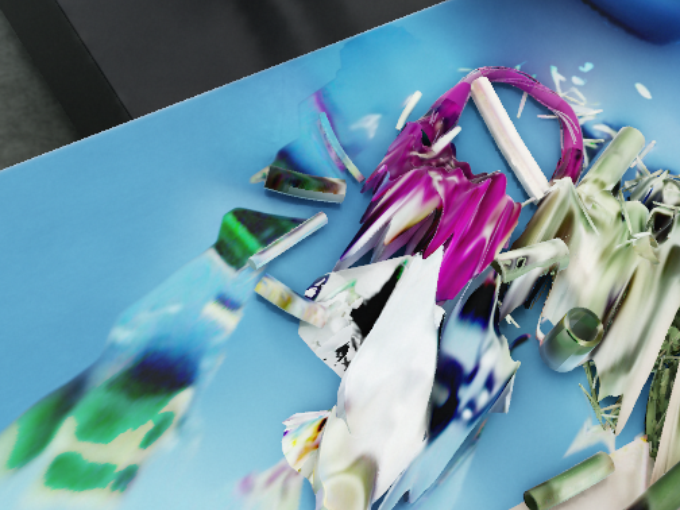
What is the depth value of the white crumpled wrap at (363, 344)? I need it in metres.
0.783

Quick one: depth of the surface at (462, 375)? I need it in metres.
0.807

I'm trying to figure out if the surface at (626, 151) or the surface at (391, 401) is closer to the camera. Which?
surface at (391, 401)

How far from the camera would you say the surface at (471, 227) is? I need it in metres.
0.826

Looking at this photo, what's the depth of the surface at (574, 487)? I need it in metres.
0.790

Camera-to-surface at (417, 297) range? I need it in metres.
0.797

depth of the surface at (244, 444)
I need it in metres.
0.764

